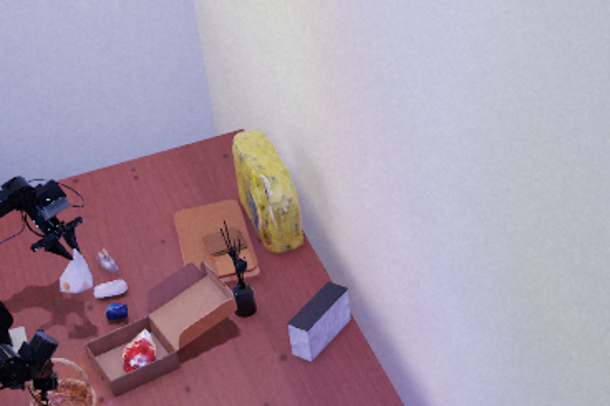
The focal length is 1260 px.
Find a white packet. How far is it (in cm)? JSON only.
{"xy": [78, 282], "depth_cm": 338.8}
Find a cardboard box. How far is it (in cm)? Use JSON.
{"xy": [209, 307], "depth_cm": 343.8}
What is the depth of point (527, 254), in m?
2.25
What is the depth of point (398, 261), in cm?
312.1
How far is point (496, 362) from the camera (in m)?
2.60
